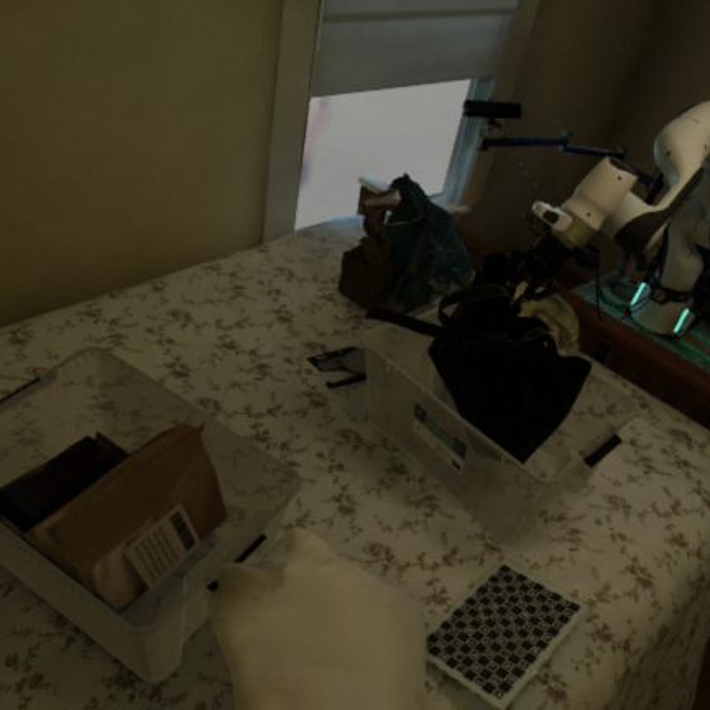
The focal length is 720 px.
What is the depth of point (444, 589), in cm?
144.2
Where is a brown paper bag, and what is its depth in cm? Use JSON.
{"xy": [359, 265], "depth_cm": 206.9}
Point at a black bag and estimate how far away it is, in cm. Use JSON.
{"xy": [482, 373], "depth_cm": 152.9}
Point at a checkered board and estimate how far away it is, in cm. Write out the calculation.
Location: (488, 615)
Edges: (464, 596), (543, 663)
Size in pixels = √((543 − 464)² + (663 − 596)²) = 104 px
Physical size ≈ 20.0 cm
Distance = focal length × physical size / size in pixels = 720 × 20.0 / 104 = 138.5 cm
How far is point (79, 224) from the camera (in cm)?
196.2
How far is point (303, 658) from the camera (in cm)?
104.9
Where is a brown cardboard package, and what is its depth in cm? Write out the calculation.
Location: (175, 498)
Edges: (84, 583), (195, 427)
Size in pixels = √((195 − 84)² + (583 − 427)²) = 191 px
Physical size ≈ 31.1 cm
Distance = focal length × physical size / size in pixels = 720 × 31.1 / 191 = 117.2 cm
